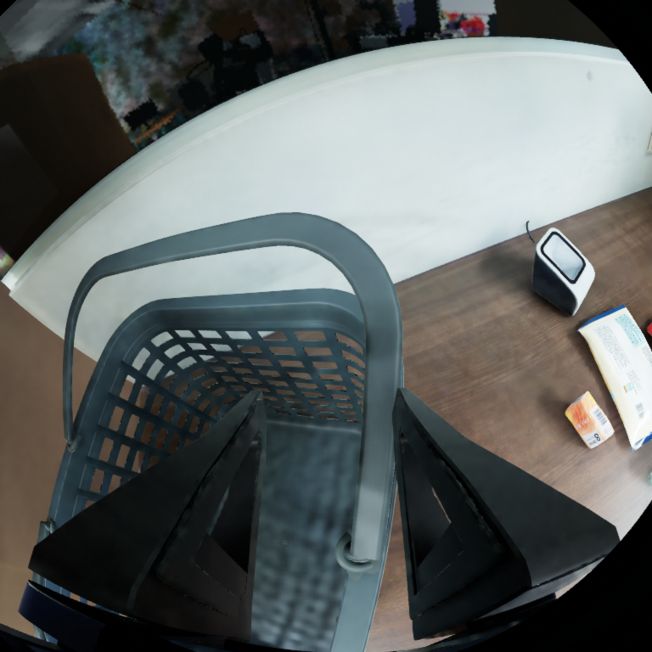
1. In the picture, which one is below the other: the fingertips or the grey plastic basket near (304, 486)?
the grey plastic basket near (304, 486)
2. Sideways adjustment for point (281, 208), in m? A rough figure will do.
left 0.06 m
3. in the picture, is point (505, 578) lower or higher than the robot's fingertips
lower
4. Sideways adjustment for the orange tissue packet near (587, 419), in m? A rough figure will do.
right 0.34 m
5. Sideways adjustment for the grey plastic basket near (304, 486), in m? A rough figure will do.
left 0.03 m
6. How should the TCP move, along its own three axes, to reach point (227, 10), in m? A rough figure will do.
left 0.11 m, then up 0.27 m, then forward 0.26 m
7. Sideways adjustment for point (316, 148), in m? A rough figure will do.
left 0.01 m
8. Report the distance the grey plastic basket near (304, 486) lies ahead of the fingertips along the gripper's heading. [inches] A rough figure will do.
6 in
